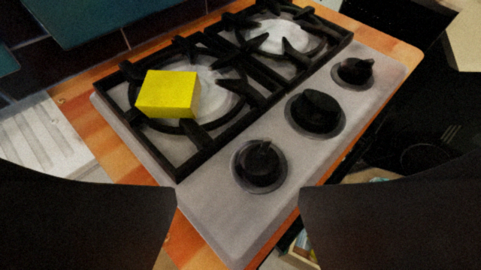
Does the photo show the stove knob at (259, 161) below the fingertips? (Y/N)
N

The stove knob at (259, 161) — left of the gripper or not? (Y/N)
N

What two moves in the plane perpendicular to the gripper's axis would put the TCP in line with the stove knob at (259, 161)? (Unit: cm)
1.6 centimetres to the right, 1.8 centimetres down

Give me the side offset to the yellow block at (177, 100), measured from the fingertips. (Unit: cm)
4.5 centimetres to the left

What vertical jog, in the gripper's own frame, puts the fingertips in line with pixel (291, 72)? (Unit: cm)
2.7 centimetres up

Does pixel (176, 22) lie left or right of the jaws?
left

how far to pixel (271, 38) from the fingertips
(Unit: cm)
about 22.3 centimetres

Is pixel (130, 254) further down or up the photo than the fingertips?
down

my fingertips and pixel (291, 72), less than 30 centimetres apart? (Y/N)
Y

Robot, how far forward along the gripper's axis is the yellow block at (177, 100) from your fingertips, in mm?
about 71 millimetres

